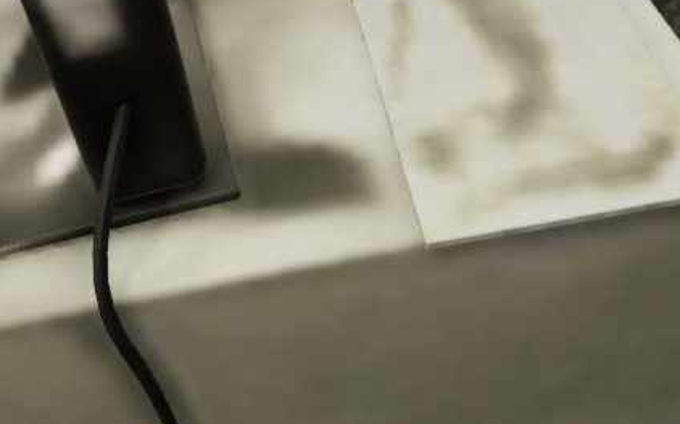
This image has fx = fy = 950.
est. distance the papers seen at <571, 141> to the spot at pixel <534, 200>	31 millimetres
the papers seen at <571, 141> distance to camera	315 millimetres
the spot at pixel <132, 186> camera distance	303 millimetres
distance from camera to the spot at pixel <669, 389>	391 millimetres
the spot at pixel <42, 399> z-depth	317 millimetres
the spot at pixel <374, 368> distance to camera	341 millimetres
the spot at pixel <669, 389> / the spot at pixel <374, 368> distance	136 millimetres
